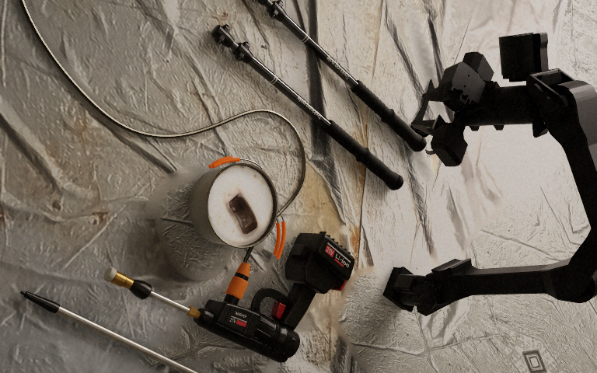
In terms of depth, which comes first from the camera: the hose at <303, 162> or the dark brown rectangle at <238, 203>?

the dark brown rectangle

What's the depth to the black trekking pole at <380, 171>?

123.2 cm

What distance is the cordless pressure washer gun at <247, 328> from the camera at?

101.0 cm

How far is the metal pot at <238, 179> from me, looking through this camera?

100.5 cm

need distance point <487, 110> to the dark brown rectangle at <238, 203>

39.2 cm

